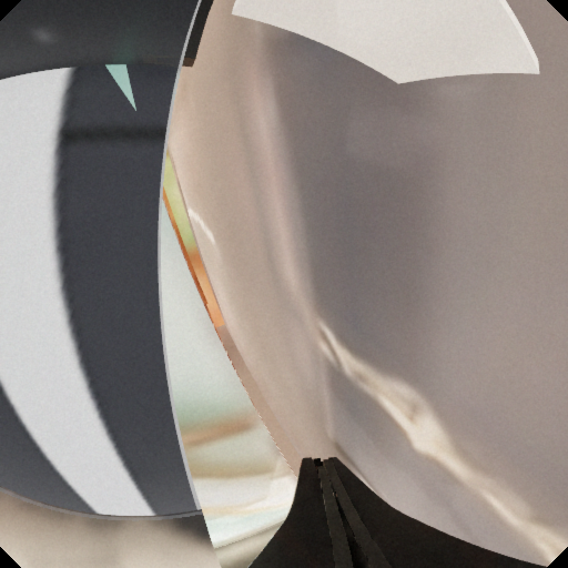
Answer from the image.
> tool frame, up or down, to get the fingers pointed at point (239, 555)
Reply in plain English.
It's down in the gripper's frame.
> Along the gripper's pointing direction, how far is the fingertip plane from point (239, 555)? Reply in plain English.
Around 2.8cm to go.
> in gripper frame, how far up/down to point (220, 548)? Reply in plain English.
You'd move 13.6cm down.
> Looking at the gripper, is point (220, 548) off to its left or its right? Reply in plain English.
Pretty sure it's left.
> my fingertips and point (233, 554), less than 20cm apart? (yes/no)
yes
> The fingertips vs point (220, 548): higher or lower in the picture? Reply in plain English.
In the picture, the fingertips appear higher than point (220, 548).
